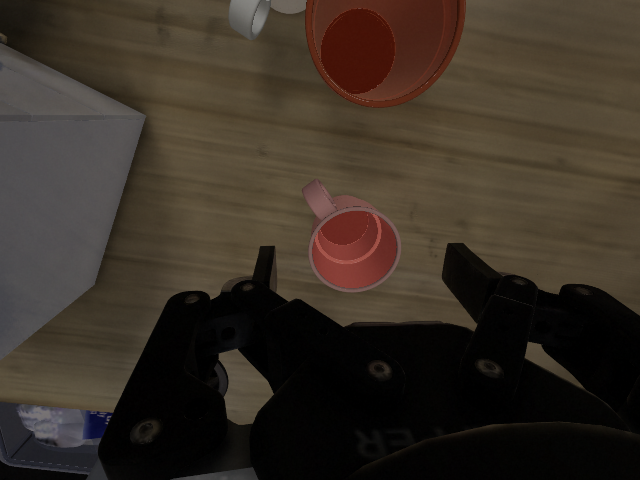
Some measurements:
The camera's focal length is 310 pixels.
farther of the pink mug at (356, 233) and the spot at pixel (336, 452) ... The pink mug at (356, 233)
which farther the spot at pixel (494, 257) or the spot at pixel (588, 352) ... The spot at pixel (494, 257)
viewer distance to the spot at pixel (37, 164) ... 149 mm
depth to the spot at pixel (281, 430) ... 65 mm
depth of the spot at pixel (476, 250) ... 289 mm
